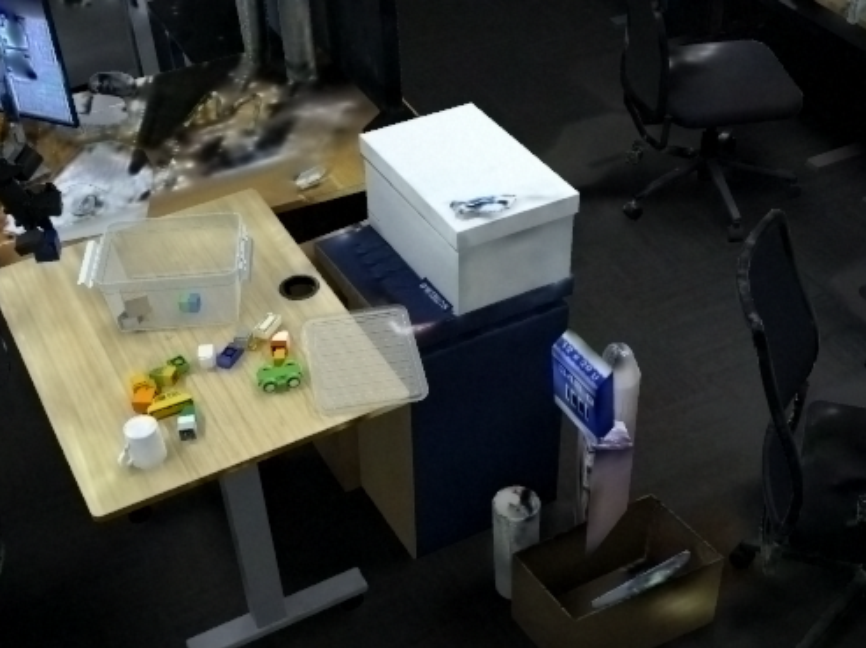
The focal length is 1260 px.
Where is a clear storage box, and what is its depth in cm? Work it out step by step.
Location: (141, 290)
Edges: (79, 279), (252, 265)
Apparent span = √((252 - 79)² + (279 - 265)²) = 174 px
Physical span ≈ 37.6 cm
Distance = focal length · physical span / apparent span = 1260 · 37.6 / 174 = 272.3 cm
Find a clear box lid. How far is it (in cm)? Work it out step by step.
Location: (368, 346)
Edges: (309, 366), (417, 350)
Apparent span = √((417 - 309)² + (366 - 350)²) = 109 px
Physical span ≈ 23.6 cm
Distance = focal length · physical span / apparent span = 1260 · 23.6 / 109 = 272.8 cm
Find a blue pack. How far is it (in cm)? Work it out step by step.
Location: (592, 376)
Edges: (551, 354), (614, 417)
Apparent span = √((614 - 551)² + (417 - 354)²) = 89 px
Physical span ≈ 20.6 cm
Distance = focal length · physical span / apparent span = 1260 · 20.6 / 89 = 291.6 cm
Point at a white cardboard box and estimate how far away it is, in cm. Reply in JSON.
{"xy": [461, 280], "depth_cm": 288.4}
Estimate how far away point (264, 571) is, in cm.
299.2
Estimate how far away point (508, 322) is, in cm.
305.2
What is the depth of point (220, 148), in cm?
358.1
